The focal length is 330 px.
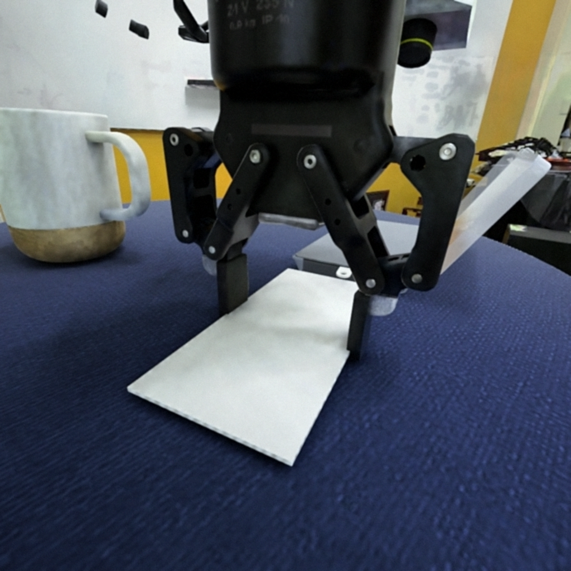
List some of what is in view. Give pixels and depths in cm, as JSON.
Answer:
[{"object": "white mug", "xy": [49, 209], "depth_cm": 24.3}, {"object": "white rectangular slab", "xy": [286, 355], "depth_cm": 15.7}, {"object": "plastic case", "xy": [501, 189], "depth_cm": 25.2}]

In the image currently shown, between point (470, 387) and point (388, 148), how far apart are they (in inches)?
4.42

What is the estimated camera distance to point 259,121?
0.140 metres

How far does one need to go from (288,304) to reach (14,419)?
13.8 cm

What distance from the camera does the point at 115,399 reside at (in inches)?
5.38

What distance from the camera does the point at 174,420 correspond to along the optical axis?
0.127 metres

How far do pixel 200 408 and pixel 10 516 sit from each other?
0.059m

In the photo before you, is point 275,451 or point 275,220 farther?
point 275,220

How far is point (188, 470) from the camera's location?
0.109 meters

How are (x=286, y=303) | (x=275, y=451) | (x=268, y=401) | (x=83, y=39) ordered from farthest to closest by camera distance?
1. (x=83, y=39)
2. (x=286, y=303)
3. (x=268, y=401)
4. (x=275, y=451)

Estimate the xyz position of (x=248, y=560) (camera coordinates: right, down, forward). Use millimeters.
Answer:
(-10, 73, 86)

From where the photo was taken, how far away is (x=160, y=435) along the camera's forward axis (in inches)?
4.77

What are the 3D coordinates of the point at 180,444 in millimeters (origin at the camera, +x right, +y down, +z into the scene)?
(-38, 58, 118)

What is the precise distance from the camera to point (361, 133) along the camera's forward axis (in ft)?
0.406

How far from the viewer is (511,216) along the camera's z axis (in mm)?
1704

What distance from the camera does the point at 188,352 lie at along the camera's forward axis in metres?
0.157

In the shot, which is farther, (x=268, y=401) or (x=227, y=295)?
(x=227, y=295)
